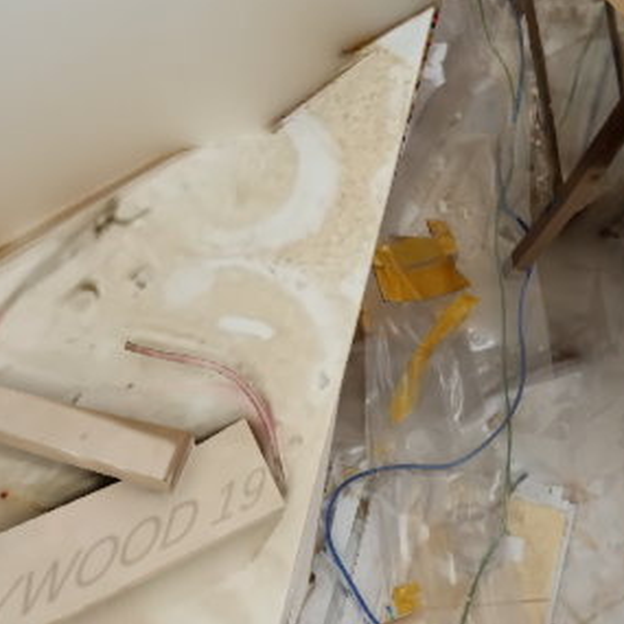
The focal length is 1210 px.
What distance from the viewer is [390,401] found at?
1.871 meters

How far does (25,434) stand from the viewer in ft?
1.914

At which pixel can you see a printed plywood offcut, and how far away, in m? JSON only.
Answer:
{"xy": [62, 574], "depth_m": 0.574}

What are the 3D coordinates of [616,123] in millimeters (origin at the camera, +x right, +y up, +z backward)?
(427, 264, -1718)

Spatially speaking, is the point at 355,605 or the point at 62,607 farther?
the point at 355,605

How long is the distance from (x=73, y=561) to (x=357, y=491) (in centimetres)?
135.3

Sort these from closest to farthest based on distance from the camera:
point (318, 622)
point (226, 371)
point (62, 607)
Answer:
1. point (62, 607)
2. point (226, 371)
3. point (318, 622)

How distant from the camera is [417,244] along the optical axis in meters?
1.968

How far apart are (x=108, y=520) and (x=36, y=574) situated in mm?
42

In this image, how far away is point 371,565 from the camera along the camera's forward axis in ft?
6.176

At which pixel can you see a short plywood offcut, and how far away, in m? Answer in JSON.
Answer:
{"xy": [55, 421], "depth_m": 0.586}

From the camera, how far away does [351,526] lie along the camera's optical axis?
1886 mm

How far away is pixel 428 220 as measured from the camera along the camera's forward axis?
2.002 metres

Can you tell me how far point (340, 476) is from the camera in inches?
75.35

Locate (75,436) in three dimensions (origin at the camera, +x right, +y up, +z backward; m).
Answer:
(-0.114, -0.060, -0.582)

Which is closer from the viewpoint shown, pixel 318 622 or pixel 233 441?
pixel 233 441

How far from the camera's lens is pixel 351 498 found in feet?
6.241

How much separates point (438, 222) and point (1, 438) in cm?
147.6

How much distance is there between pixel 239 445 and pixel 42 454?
98 millimetres
